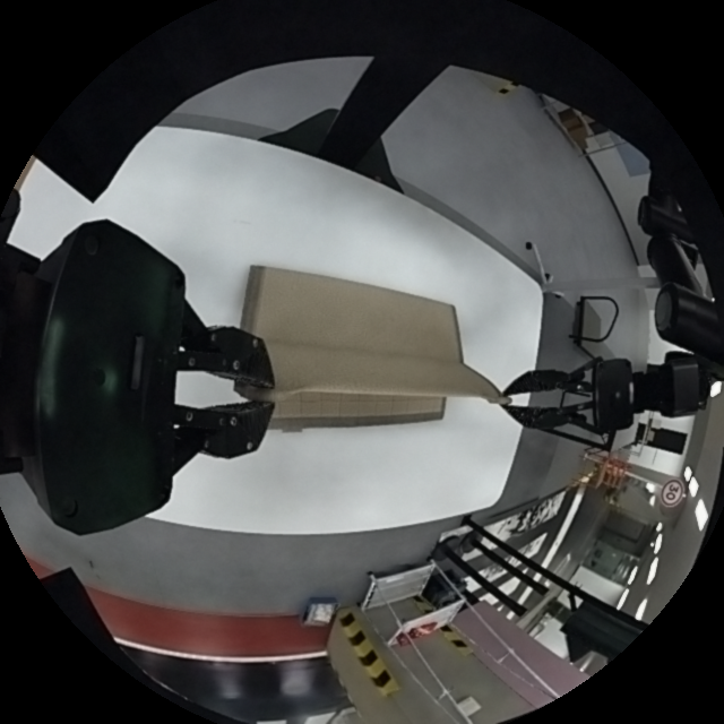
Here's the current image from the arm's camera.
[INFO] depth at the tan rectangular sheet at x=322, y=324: 32.8 cm
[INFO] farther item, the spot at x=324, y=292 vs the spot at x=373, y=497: The spot at x=373, y=497
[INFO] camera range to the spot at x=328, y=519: 39.3 cm
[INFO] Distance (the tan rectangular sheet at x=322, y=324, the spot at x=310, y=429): 15.1 cm
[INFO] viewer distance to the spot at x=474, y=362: 49.1 cm
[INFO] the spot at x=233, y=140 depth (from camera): 27.5 cm
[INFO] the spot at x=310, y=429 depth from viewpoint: 36.9 cm
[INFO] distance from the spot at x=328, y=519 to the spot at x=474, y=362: 39.2 cm
